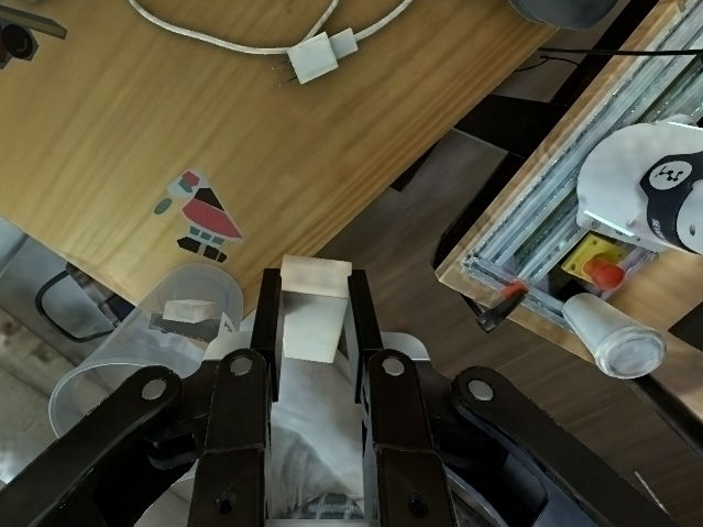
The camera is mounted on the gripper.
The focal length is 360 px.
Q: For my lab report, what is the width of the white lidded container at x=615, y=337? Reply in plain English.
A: roughly 89 millimetres
